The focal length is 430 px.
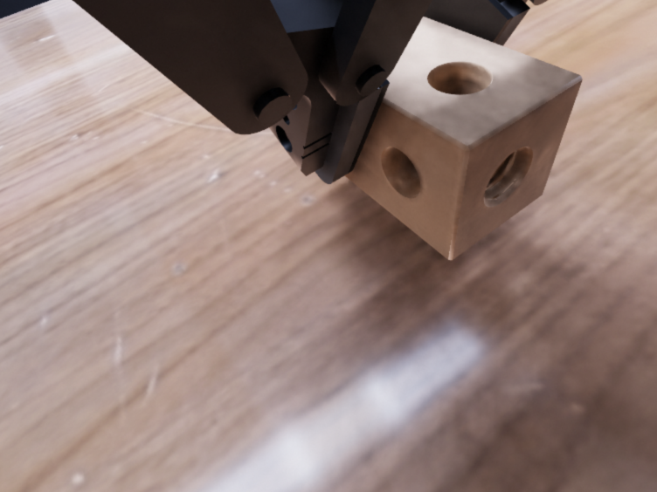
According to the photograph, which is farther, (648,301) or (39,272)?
(39,272)

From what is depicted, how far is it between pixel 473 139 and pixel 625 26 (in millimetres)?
167

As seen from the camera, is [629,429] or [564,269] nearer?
[629,429]

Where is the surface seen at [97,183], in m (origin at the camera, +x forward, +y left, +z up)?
(0.158, 0.086, 0.023)

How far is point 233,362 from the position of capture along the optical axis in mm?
110

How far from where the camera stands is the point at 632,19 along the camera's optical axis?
18.2cm

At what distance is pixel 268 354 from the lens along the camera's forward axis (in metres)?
0.111

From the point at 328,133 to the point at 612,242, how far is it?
0.086 metres

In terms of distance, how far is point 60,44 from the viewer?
23.4cm

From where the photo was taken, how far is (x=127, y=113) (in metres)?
0.184

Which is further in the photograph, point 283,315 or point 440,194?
point 283,315

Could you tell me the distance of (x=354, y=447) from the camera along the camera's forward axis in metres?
0.096

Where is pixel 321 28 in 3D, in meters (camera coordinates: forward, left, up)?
(0.056, 0.001, 0.029)

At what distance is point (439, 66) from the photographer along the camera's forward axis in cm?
8.4

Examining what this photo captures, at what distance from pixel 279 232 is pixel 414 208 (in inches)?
2.16

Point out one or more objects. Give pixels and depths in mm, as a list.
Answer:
- wooden block (451, 142): 70 mm

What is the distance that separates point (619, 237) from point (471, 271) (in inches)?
1.63

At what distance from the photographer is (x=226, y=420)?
0.335 feet
